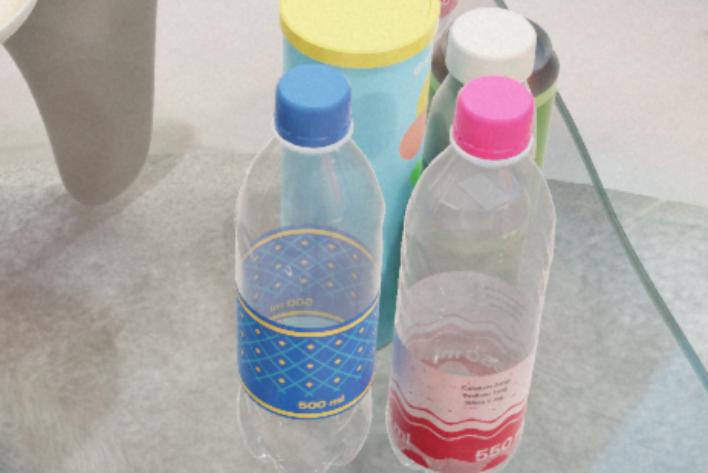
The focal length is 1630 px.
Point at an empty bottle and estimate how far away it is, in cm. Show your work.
Position in the image: (283, 371)
Endpoints: (235, 271), (380, 271)
Apparent size = 380 - 235 = 145 px
Physical size ~ 6.2 cm
Distance from the camera = focal length * physical size / apparent size = 1630 * 6.2 / 145 = 69.7 cm
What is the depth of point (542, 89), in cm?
82.4
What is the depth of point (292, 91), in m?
0.642
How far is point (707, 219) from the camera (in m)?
1.458
